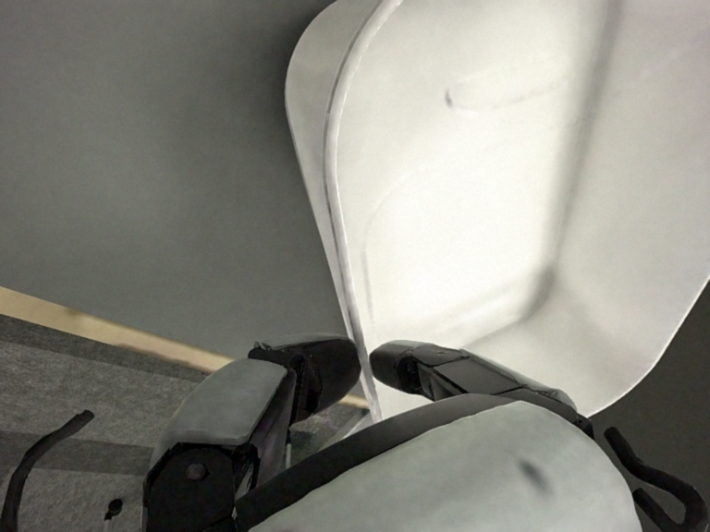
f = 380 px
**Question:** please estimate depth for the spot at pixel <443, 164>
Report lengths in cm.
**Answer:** 21.8 centimetres

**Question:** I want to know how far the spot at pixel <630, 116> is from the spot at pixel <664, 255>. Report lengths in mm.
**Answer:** 85 millimetres

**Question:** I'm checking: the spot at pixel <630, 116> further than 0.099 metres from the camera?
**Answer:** yep

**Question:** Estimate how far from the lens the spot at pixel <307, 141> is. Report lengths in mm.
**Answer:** 115 millimetres

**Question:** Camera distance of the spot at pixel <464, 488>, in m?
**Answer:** 0.061 metres

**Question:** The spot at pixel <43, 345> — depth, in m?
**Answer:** 1.135 metres

